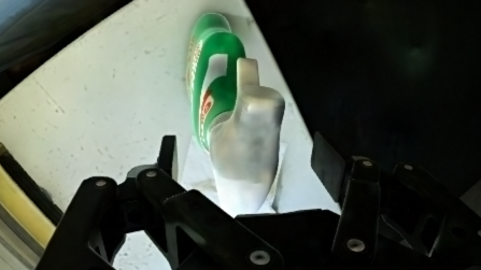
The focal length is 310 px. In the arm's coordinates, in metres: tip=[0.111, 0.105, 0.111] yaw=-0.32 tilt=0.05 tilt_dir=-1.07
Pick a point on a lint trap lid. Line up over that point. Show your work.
Lint trap lid: at (43, 225)
Going straight down, the gripper lands at: (238, 129)
Error right in the image ≈ -0.267 m
Error up in the image ≈ -0.252 m
Image right, in the arm's axes = (cos(yaw), sin(yaw)) = (cos(-0.32), sin(-0.32)) = (0.949, -0.315)
Image up, in the arm's axes = (-sin(yaw), cos(yaw)) = (0.315, 0.949)
Move = error right × image right + error up × image up = -0.267 × (0.949, -0.315) + (-0.252) × (0.315, 0.949) = (-0.333, -0.155) m
New position = tip + move = (0.111, 0.105) + (-0.333, -0.155) = (-0.222, -0.050) m
Distance to move = √((-0.333)² + (-0.155)²) = 0.367 m
Lined up already (within 0.02 m)? 0.367 ≥ 0.02, so no
